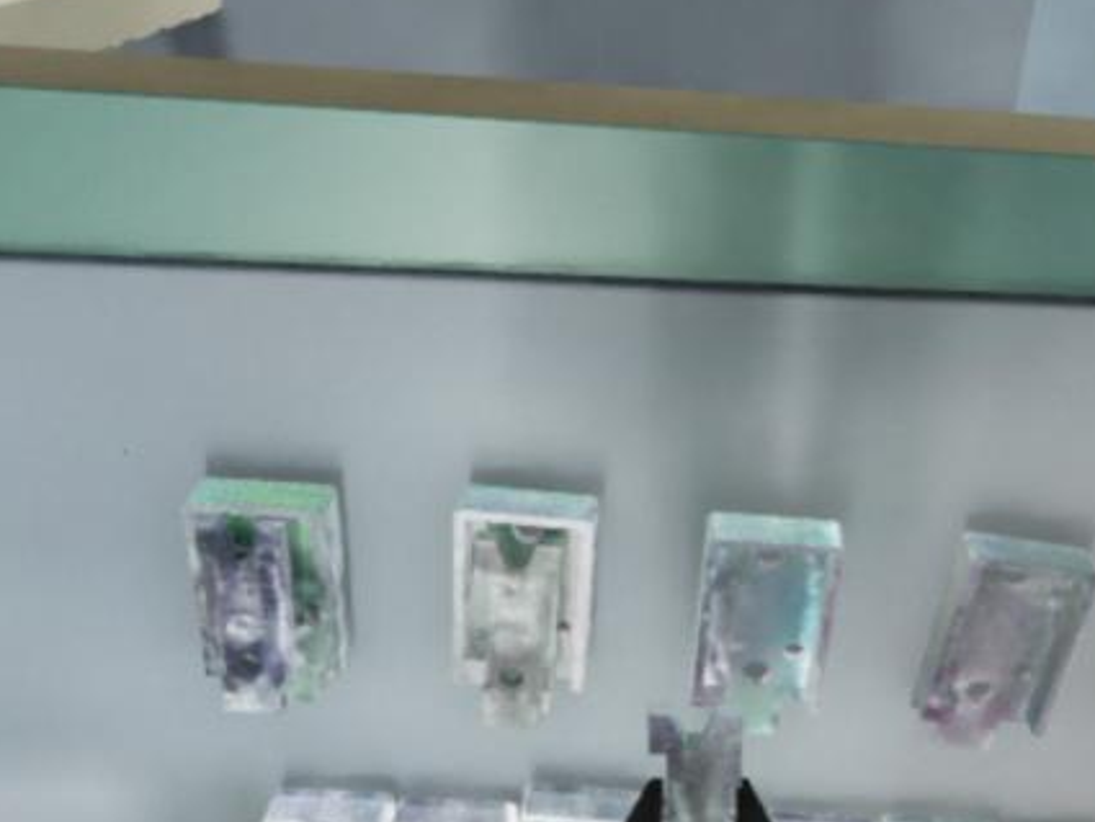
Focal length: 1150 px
the housing located at column 1000, row 622 real width - 2.0 centimeters
the translucent housing located at column 735, row 614 grip opening - 1.9 centimeters
